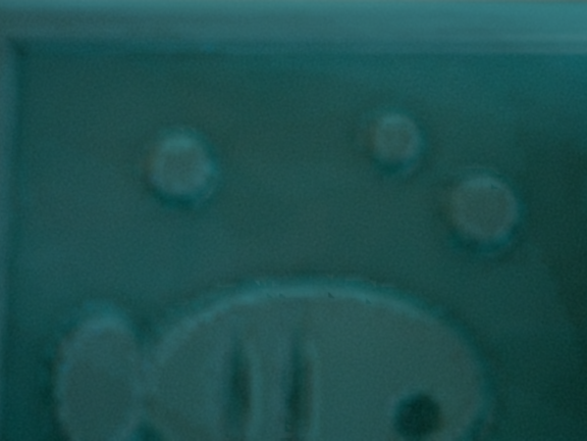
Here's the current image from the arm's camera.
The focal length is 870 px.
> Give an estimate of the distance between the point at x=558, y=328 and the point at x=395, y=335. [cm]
1.2 centimeters
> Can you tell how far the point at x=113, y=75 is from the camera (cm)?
6.7 centimeters
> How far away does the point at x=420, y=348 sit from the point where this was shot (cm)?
6.3 centimeters
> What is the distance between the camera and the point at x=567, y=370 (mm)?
65 millimeters
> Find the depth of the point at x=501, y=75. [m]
0.068 meters
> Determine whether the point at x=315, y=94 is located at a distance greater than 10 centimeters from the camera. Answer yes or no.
no
